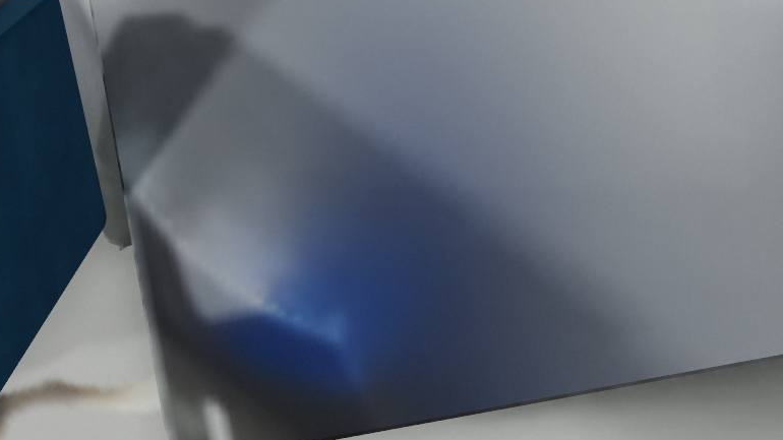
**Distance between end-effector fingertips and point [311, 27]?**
0.8 inches

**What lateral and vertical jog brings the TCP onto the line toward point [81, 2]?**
1.7 inches left, 0.1 inches up

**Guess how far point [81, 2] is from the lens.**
3.9 inches

